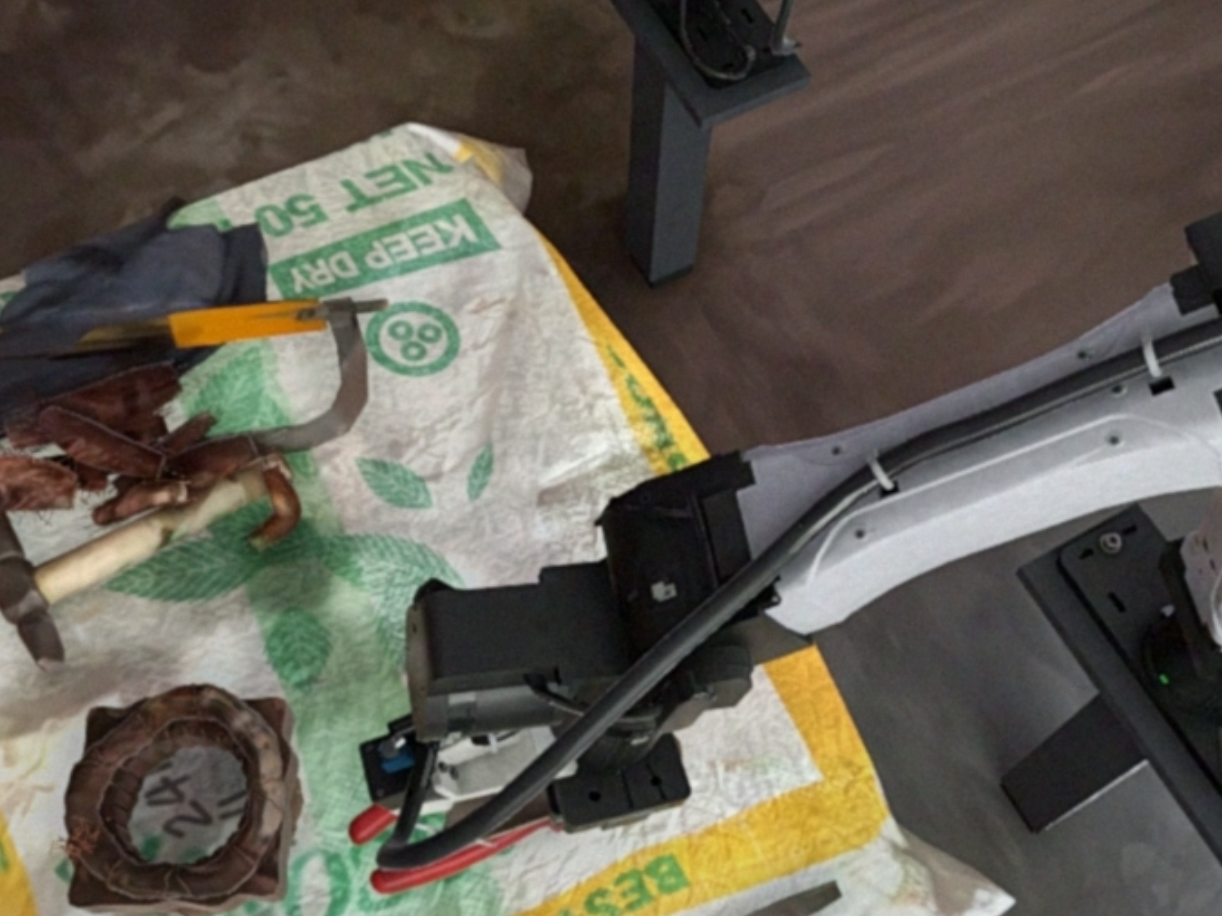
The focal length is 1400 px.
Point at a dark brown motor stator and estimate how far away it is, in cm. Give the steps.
Position in the image: (270, 766)
Opposite edges: (63, 793), (301, 806)
Apparent size = √((301 - 63)² + (806 - 793)²) = 238 px
True size ≈ 12.4 cm
Depth = focal length × true size / apparent size = 1400 × 12.4 / 238 = 72.9 cm
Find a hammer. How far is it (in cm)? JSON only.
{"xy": [17, 574], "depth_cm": 82.9}
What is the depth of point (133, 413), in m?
0.885
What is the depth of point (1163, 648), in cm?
82.5
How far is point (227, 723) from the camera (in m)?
0.753
